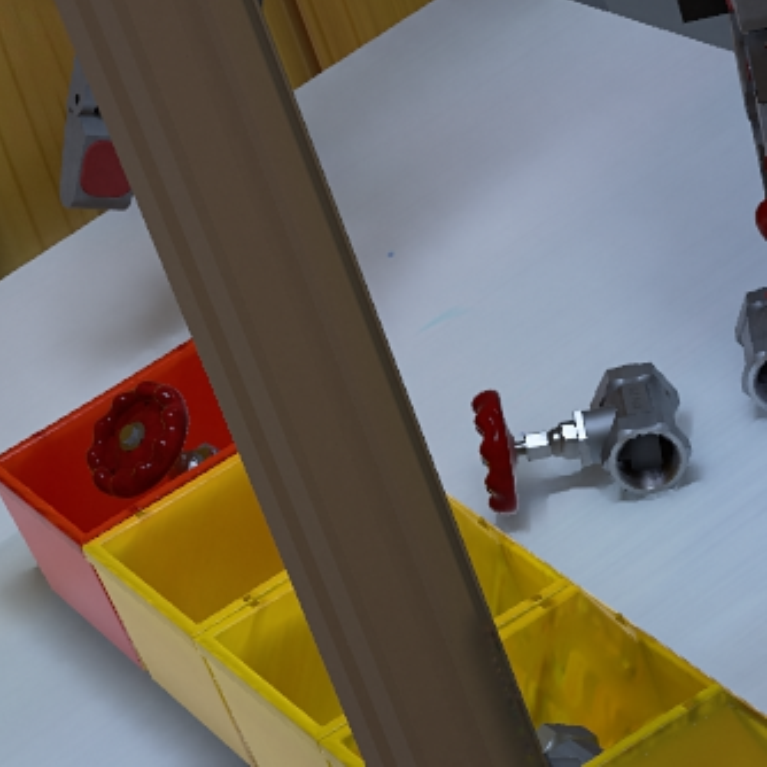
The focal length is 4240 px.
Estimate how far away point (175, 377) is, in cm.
218.4
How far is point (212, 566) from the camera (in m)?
2.080
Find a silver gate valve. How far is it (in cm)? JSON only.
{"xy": [602, 435], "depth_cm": 207.5}
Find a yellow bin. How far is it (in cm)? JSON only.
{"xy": [194, 543], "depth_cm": 207.2}
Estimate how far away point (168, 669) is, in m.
2.042
